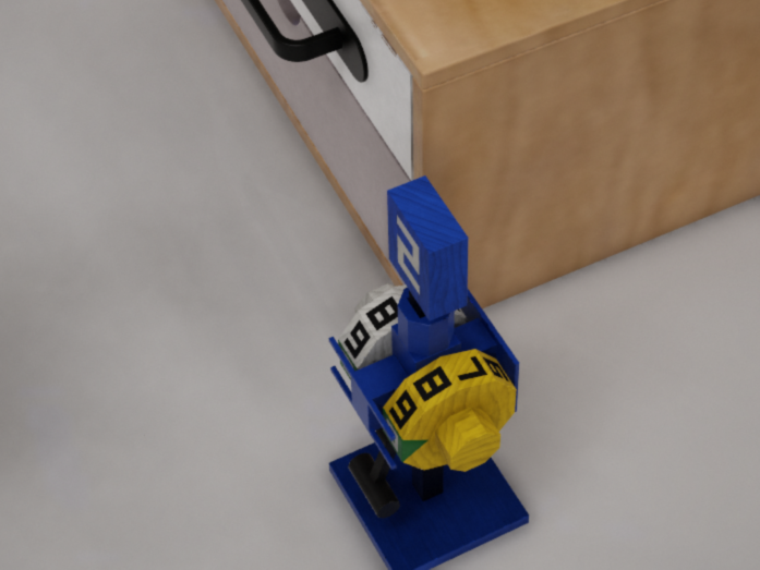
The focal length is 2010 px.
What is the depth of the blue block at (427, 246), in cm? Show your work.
Real size: about 6.4 cm
Opposite edges: (390, 189), (466, 306)
Apparent size = sqrt((466 - 390)^2 + (306 - 189)^2) = 140 px
Depth = focal length * real size / apparent size = 2010 * 6.4 / 140 = 91.9 cm
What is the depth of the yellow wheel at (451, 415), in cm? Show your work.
Real size: about 6.2 cm
Opposite edges: (395, 451), (510, 379)
Apparent size = sqrt((510 - 395)^2 + (451 - 379)^2) = 136 px
Depth = focal length * real size / apparent size = 2010 * 6.2 / 136 = 91.6 cm
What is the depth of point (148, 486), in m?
1.046
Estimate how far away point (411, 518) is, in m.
1.018
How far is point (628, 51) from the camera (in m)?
1.010
